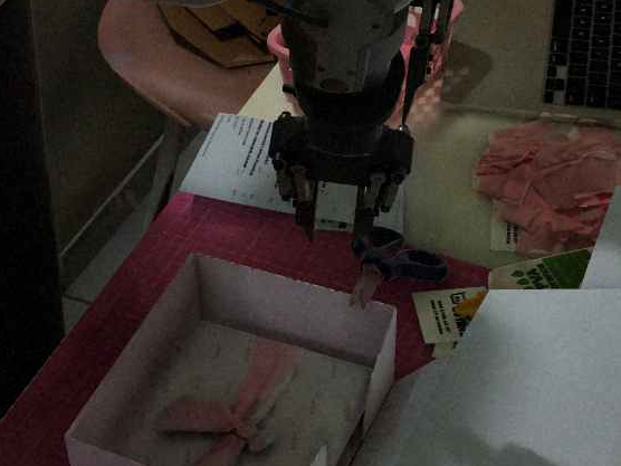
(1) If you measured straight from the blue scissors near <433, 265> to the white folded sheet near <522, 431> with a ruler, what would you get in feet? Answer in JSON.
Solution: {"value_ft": 0.9}
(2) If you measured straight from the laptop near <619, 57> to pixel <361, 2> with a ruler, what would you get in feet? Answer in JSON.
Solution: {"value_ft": 2.6}
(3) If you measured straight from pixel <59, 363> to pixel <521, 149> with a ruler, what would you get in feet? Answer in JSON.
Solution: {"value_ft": 1.5}
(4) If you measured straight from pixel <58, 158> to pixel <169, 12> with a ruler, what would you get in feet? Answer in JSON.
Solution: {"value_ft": 1.1}
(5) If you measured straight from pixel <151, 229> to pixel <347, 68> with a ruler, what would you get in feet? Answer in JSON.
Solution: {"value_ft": 1.8}
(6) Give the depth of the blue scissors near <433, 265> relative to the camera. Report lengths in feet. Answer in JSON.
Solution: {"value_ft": 5.2}
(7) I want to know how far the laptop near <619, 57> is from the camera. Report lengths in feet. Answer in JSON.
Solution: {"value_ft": 5.9}
